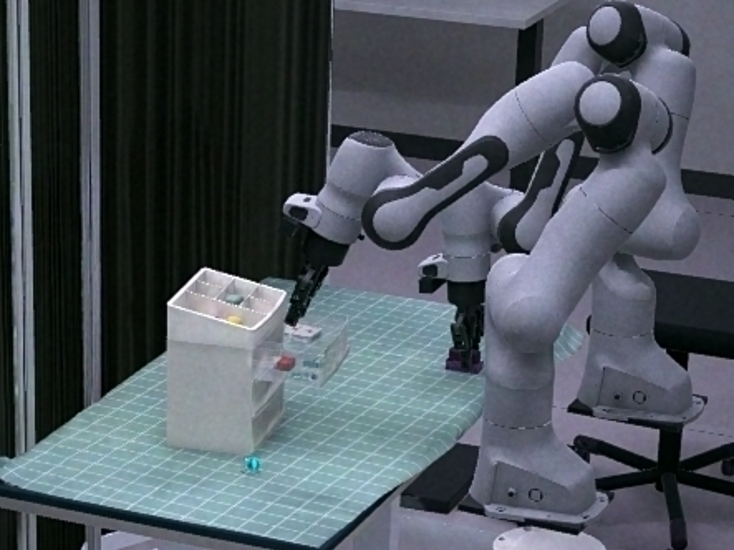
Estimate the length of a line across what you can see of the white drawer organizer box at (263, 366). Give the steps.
Real size ≈ 27.9 cm
Endpoints: (167, 354), (332, 375)
Apparent size = √((332 - 167)² + (375 - 354)²) = 166 px
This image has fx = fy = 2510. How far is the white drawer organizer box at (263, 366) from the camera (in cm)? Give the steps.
Distance from the camera = focal length · real size / apparent size = 2510 · 27.9 / 166 = 421.9 cm
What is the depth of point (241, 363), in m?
4.172
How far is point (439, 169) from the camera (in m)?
3.941
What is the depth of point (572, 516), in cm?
397.3
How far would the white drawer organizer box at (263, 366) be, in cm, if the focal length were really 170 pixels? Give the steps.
Distance from the camera = focal length · real size / apparent size = 170 · 27.9 / 166 = 28.6 cm
